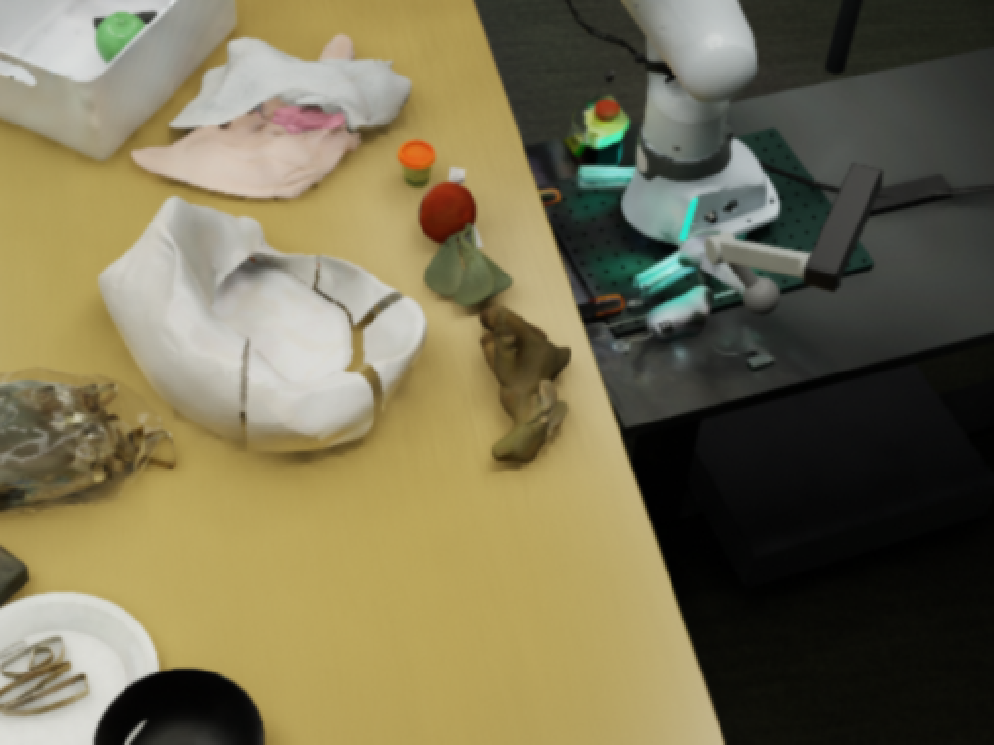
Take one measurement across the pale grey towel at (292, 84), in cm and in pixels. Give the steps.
Physical span: about 30.6 cm
Edges: (202, 83), (411, 87)
Span in pixels = sqrt((411 - 202)^2 + (87 - 83)^2) = 209 px
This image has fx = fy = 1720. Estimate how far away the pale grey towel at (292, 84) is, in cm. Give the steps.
Depth = focal length * physical span / span in pixels = 1720 * 30.6 / 209 = 251.8 cm
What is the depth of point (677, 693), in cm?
186.9
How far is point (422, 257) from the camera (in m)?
2.292
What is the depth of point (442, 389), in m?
2.142
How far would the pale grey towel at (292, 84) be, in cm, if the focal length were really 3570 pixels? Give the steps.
Depth = focal length * physical span / span in pixels = 3570 * 30.6 / 209 = 522.7 cm
